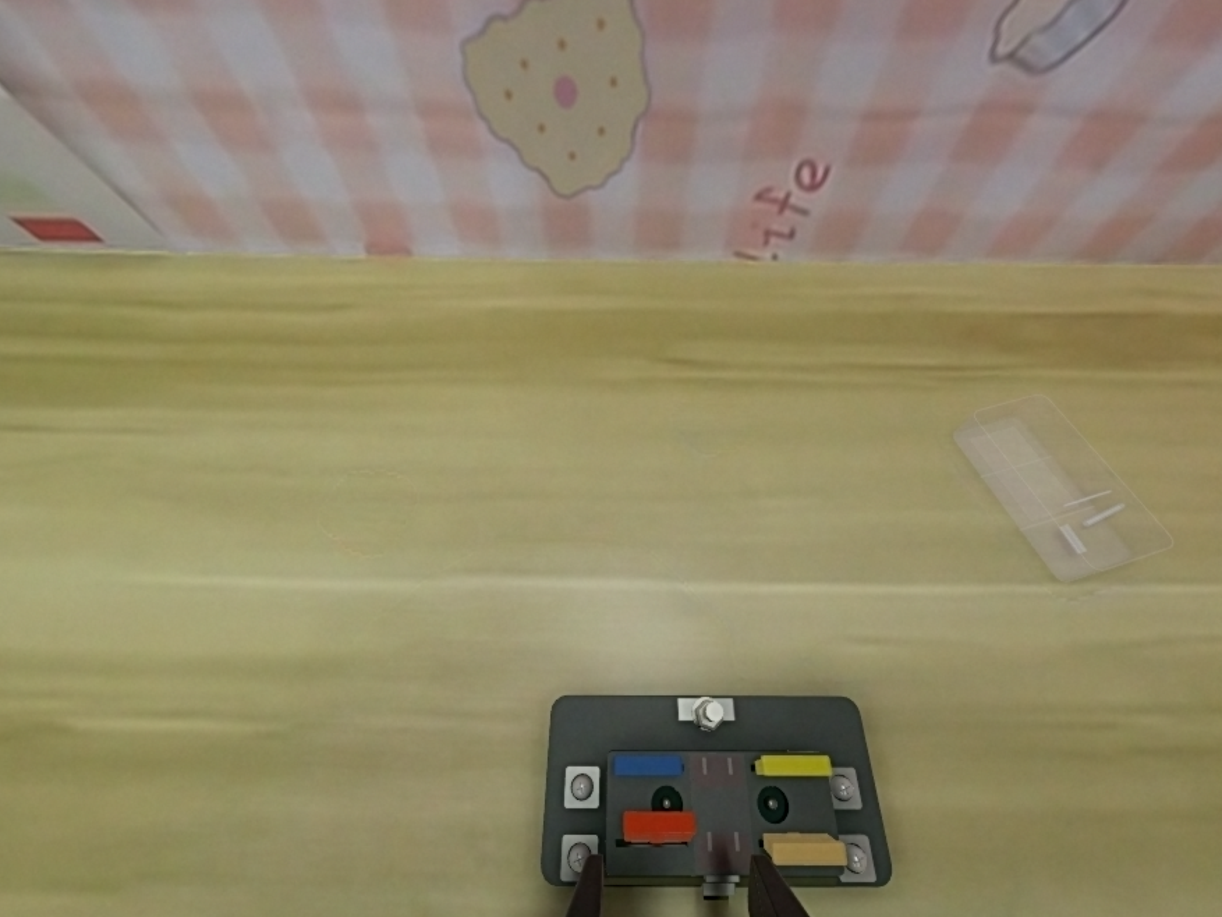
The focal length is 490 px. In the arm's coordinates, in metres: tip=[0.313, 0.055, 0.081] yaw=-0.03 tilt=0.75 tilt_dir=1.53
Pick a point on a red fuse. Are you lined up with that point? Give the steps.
Red fuse: at (672, 827)
Spot straight below the gripper: (664, 847)
Gap right in the picture ≈ 0.001 m
Gap up in the picture ≈ 0.006 m
Picture right, in the arm's axes = (cos(yaw), sin(yaw)) = (cos(-0.03), sin(-0.03)) = (1.000, -0.030)
Picture up, in the arm's axes = (-sin(yaw), cos(yaw)) = (0.030, 1.000)
Move = gap right × picture right + gap up × picture up = 0.001 × (1.000, -0.030) + 0.006 × (0.030, 1.000) = (0.001, 0.006) m
Target = tip + move = (0.313, 0.055) + (0.001, 0.006) = (0.314, 0.061) m
Length of the move = √(0.001² + 0.006²) = 0.006 m
Lined up (within 0.02 m)? 0.006 < 0.02, so yes
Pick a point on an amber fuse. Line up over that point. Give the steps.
Amber fuse: at (789, 853)
Spot straight below the gripper: (664, 847)
Gap right in the picture ≈ 0.029 m
Gap up in the picture ≈ 0.001 m
Picture right, in the arm's axes = (cos(yaw), sin(yaw)) = (cos(-0.03), sin(-0.03)) = (1.000, -0.030)
Picture up, in the arm's axes = (-sin(yaw), cos(yaw)) = (0.030, 1.000)
Move = gap right × picture right + gap up × picture up = 0.029 × (1.000, -0.030) + 0.001 × (0.030, 1.000) = (0.029, 0.000) m
Target = tip + move = (0.313, 0.055) + (0.029, 0.000) = (0.342, 0.055) m
Length of the move = √(0.029² + 0.000²) = 0.029 m
Lined up before moving (within 0.02 m)? 0.029 ≥ 0.02, so no
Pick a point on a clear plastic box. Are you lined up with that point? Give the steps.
Clear plastic box: at (1080, 488)
Spot straight below the gripper: (664, 847)
Gap right in the picture ≈ 0.178 m
Gap up in the picture ≈ 0.114 m
Picture right, in the arm's axes = (cos(yaw), sin(yaw)) = (cos(-0.03), sin(-0.03)) = (1.000, -0.030)
Picture up, in the arm's axes = (-sin(yaw), cos(yaw)) = (0.030, 1.000)
Move = gap right × picture right + gap up × picture up = 0.178 × (1.000, -0.030) + 0.114 × (0.030, 1.000) = (0.181, 0.109) m
Target = tip + move = (0.313, 0.055) + (0.181, 0.109) = (0.494, 0.164) m
Length of the move = √(0.181² + 0.109²) = 0.211 m
Lined up (within 0.02 m)? 0.211 ≥ 0.02, so no
